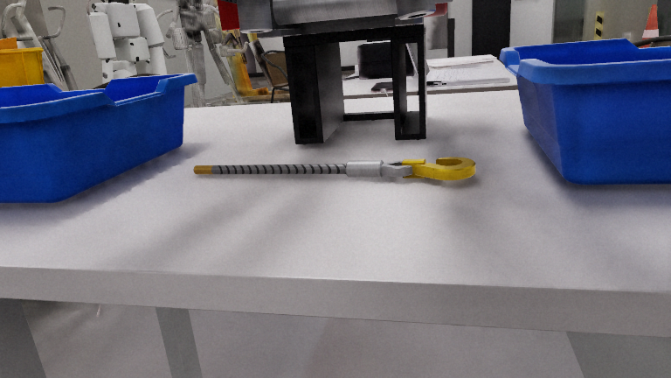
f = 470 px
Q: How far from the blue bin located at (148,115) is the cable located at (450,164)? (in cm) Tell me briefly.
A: Best guess: 28.9 centimetres.
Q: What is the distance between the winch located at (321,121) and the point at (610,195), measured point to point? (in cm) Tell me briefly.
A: The distance is about 26.7 centimetres.
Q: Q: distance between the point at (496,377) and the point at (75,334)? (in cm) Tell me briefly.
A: That's roughly 129.7 centimetres.
